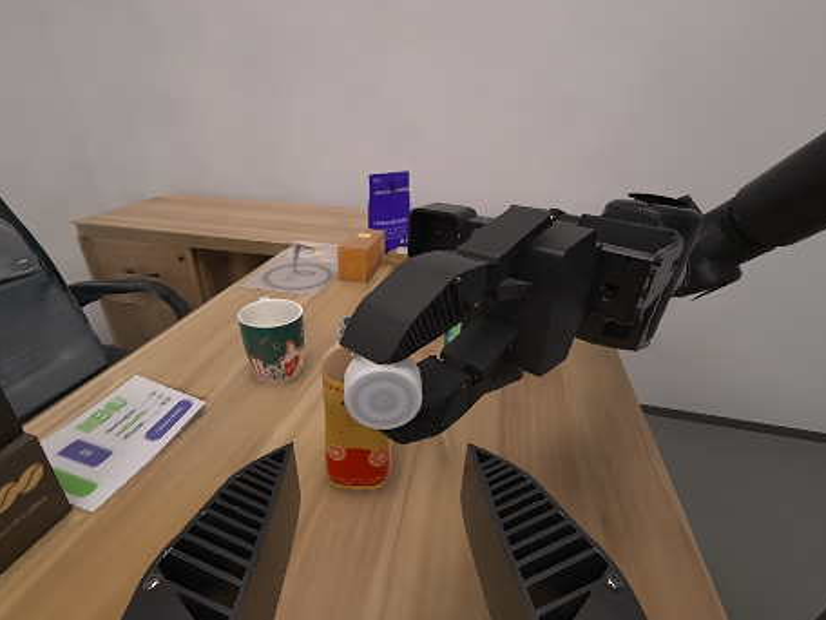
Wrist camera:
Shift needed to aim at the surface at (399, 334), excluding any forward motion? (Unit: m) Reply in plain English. In the plane at right angles to the fingers, the tool must move to align with the surface at (399, 334) by 0.007 m right and 0.027 m up.
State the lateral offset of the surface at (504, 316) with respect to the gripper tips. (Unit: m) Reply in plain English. With respect to the gripper tips, the lateral displacement of the surface at (504, 316) is 0.071 m right.
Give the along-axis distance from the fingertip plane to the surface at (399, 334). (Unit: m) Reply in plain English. Depth-wise, along the approach, the surface at (399, 334) lies in front of the fingers by 0.036 m.
